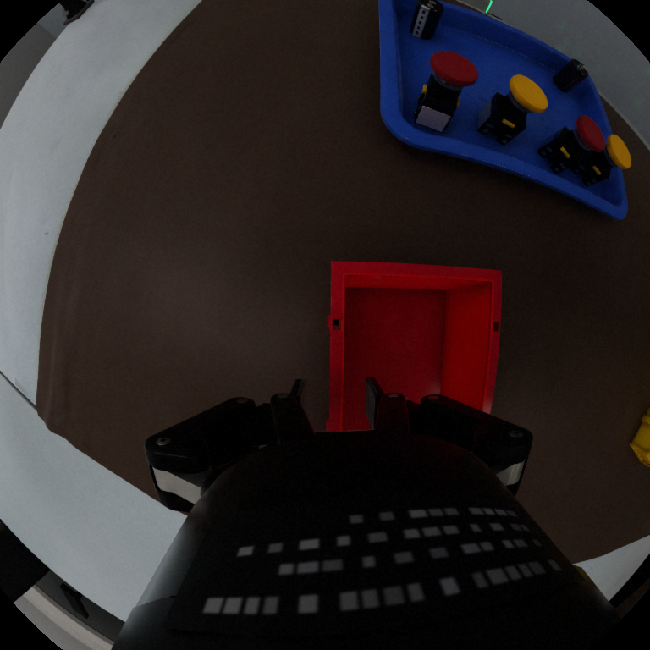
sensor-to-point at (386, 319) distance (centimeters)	23.3
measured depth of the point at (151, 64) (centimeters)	21.1
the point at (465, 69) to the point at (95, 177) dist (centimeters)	38.5
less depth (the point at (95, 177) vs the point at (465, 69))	point at (465, 69)
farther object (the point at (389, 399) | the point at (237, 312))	point at (237, 312)
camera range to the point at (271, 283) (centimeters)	23.7
